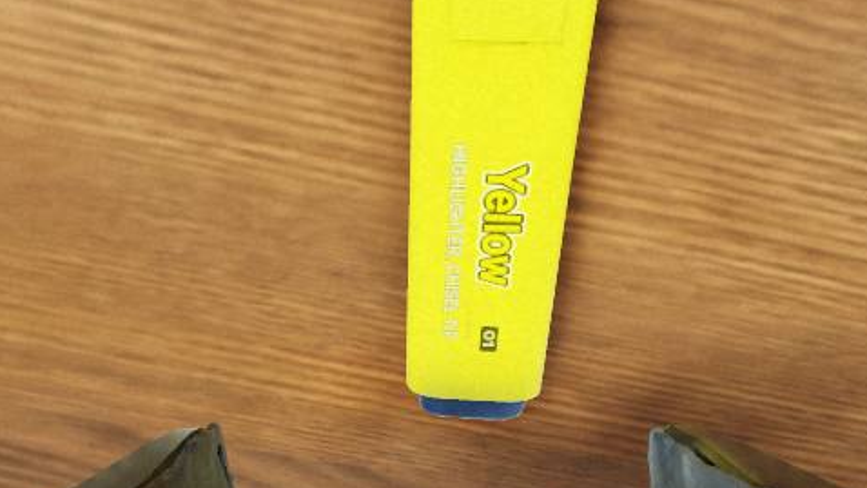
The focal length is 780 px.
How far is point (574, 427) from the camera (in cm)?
15.7
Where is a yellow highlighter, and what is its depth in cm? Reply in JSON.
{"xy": [506, 115], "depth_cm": 10.7}
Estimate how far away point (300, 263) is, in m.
0.14
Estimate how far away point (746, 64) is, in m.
0.12
